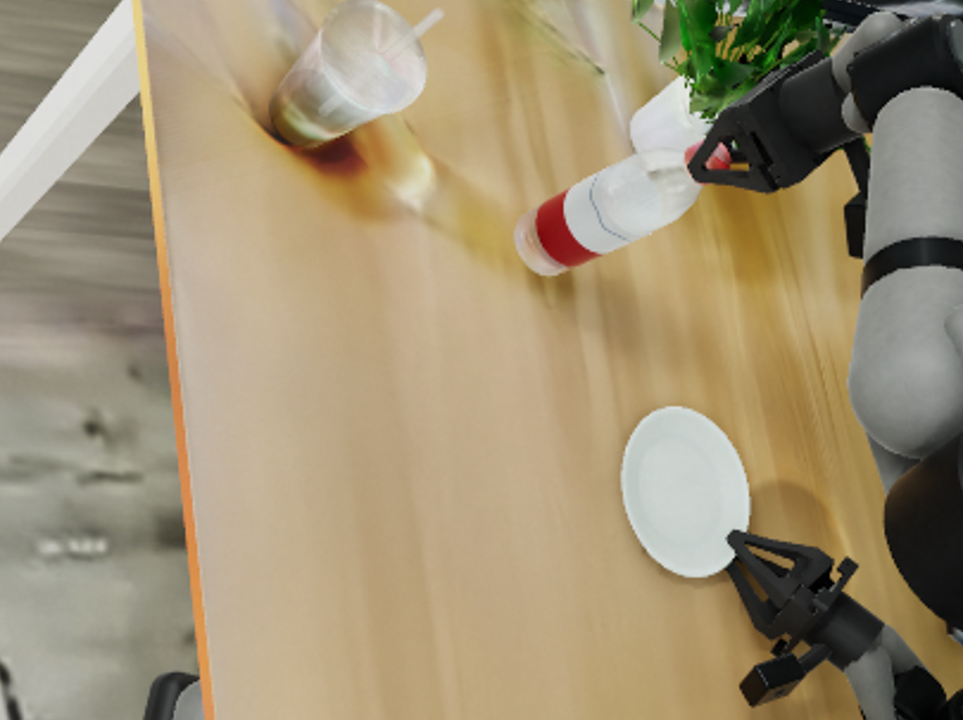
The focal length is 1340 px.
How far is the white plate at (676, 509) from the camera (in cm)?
118.4
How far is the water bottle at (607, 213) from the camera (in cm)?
109.0
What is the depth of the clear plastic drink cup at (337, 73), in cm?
108.7
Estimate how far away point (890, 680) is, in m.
1.142
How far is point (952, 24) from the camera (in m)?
0.748
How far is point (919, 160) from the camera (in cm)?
69.7
